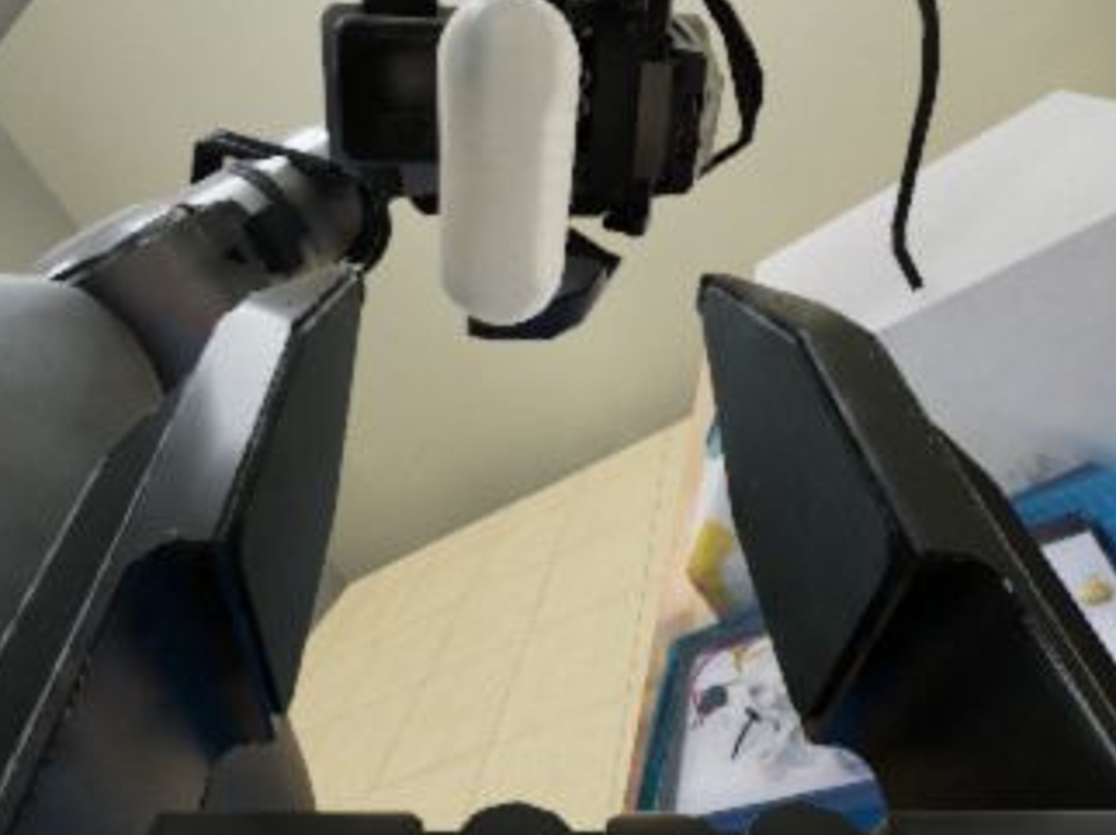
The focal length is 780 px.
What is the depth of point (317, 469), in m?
0.08
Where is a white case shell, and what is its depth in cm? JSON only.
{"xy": [497, 102], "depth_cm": 12.4}
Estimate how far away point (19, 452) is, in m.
0.21
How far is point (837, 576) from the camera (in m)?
0.06
